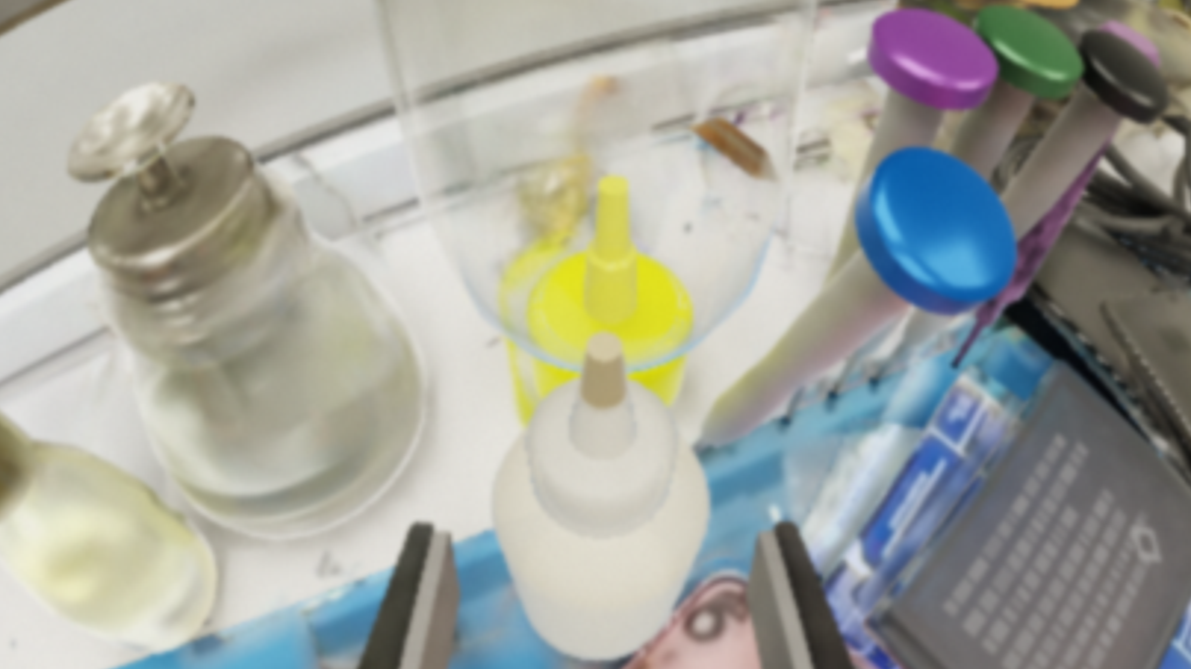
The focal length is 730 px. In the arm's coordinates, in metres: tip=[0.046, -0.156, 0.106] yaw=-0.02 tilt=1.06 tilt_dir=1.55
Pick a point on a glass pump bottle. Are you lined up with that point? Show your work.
Glass pump bottle: pixel (346, 399)
Going straight down, the gripper lands at: (601, 608)
Offset right in the image: about -0.055 m
Offset up in the image: about 0.037 m
Image right, in the arm's axes = (cos(yaw), sin(yaw)) = (cos(-0.02), sin(-0.02)) = (1.000, -0.020)
Image up, in the arm's axes = (-sin(yaw), cos(yaw)) = (0.020, 1.000)
Move = offset right * image right + offset up * image up = -0.055 * (1.000, -0.020) + 0.037 * (0.020, 1.000) = (-0.054, 0.038) m
Goal = tip + move = (0.046, -0.156) + (-0.054, 0.038) = (-0.008, -0.118) m
Distance to move = sqrt((-0.054)^2 + 0.038^2) = 0.066 m
Lined up (within 0.02 m)? 0.066 >= 0.02, so no
